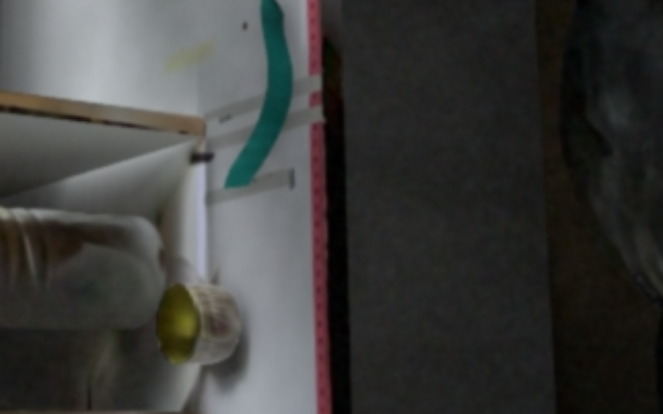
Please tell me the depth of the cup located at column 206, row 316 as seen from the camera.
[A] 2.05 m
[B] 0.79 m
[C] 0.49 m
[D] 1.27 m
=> B
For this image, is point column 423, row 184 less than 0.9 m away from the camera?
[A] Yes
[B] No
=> B
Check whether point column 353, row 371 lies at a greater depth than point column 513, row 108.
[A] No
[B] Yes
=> A
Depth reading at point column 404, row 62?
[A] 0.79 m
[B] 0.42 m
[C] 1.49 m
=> C
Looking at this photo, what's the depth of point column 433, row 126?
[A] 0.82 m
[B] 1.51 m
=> B
